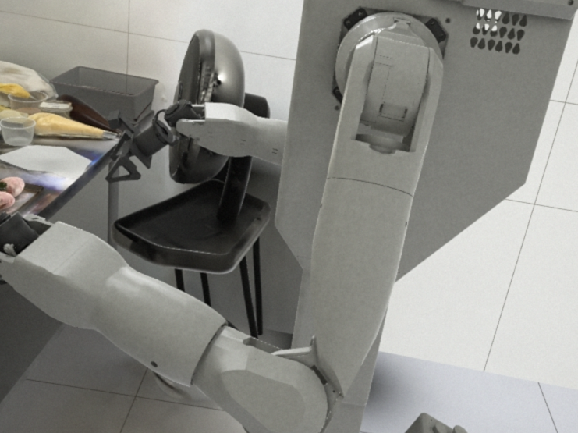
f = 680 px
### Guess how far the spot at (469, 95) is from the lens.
39.7 in

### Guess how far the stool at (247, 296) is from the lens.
89.4 in

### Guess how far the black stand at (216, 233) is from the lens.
84.0 in

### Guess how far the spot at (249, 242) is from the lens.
83.8 in

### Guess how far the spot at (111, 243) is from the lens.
99.4 in

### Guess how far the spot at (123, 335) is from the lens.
33.8 in

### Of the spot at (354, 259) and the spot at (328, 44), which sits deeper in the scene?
the spot at (328, 44)

